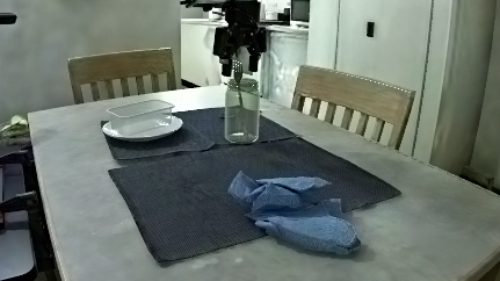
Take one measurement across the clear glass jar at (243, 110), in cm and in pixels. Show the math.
Physical size: about 7.6 cm
Endpoints: (225, 110), (259, 110)
Size in pixels = 259 - 225 = 34 px
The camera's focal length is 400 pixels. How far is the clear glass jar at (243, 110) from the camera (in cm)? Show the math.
Depth = focal length * physical size / size in pixels = 400 * 7.6 / 34 = 89.4 cm
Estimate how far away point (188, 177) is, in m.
0.718
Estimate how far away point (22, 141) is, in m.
1.558
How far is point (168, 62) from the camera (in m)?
1.482
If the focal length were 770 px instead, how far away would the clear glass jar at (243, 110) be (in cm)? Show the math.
Depth = focal length * physical size / size in pixels = 770 * 7.6 / 34 = 172.1 cm
